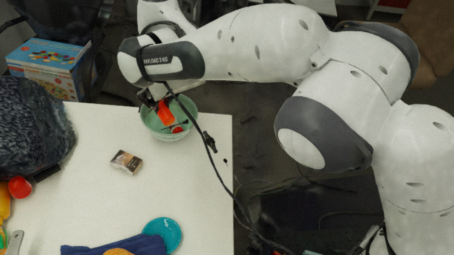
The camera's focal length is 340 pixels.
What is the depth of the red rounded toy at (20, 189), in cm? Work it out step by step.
Actual span ≈ 6.1 cm
Opposite edges: (10, 179), (27, 196)
Span in the image = √((27 − 10)² + (196 − 179)²) = 24 px
Distance = focal length × actual span / span in the image = 340 × 6.1 / 24 = 86.4 cm
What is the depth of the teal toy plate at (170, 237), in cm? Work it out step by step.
Actual span ≈ 9.5 cm
Opposite edges: (150, 221), (178, 244)
Span in the image = √((178 − 150)² + (244 − 221)²) = 36 px
Distance = focal length × actual span / span in the image = 340 × 9.5 / 36 = 89.7 cm
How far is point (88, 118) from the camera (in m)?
1.057
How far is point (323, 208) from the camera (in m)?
1.014
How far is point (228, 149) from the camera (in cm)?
105.1
